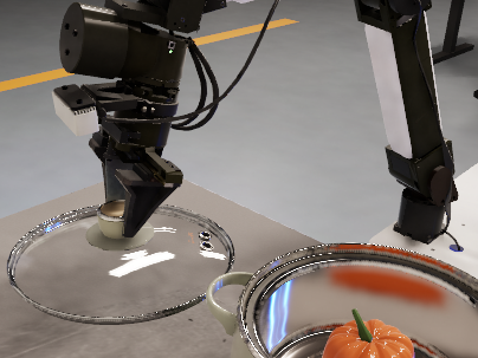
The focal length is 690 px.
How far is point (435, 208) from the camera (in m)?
0.92
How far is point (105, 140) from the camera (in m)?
0.70
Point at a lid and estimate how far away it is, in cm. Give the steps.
Position in the image: (94, 274)
Opposite edges: (7, 262), (234, 262)
Apparent size = 234 − 7 = 227 px
Actual size ≈ 23.3 cm
Distance from the camera = focal length × actual size / apparent size = 690 × 23.3 / 227 = 70.8 cm
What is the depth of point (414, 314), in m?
0.67
